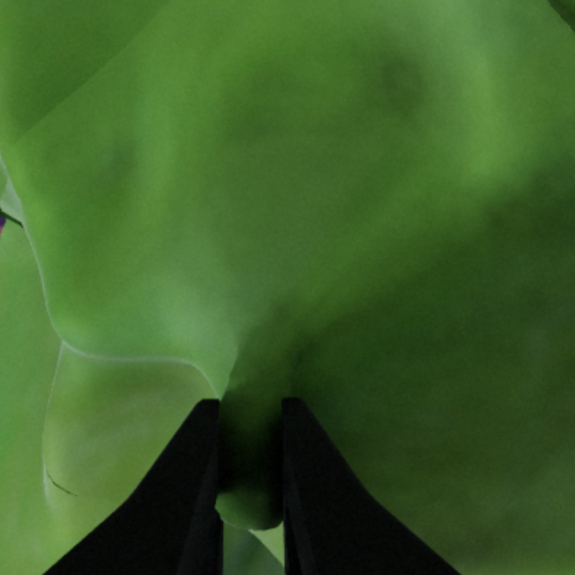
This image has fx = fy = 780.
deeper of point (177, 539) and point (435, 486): point (435, 486)
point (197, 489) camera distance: 83 mm
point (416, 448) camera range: 138 mm
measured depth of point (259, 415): 109 mm
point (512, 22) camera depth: 142 mm
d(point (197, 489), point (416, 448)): 65 mm
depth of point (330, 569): 67 mm
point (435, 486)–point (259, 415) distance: 52 mm
